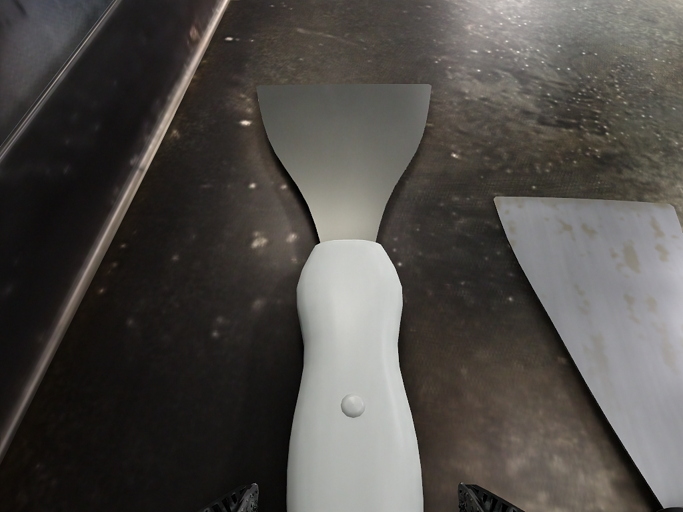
**Question:** How much distance separates the camera from the scraper near 360,329?
**Answer:** Roughly 16.4 cm

**Question:** depth of point 617,362
**Answer:** Roughly 17.6 cm

**Question:** Quick one: depth of point 270,508?
**Answer:** Roughly 15.3 cm

**Question:** Guess how far point 599,404 is from the lens.
**Answer:** Roughly 16.6 cm

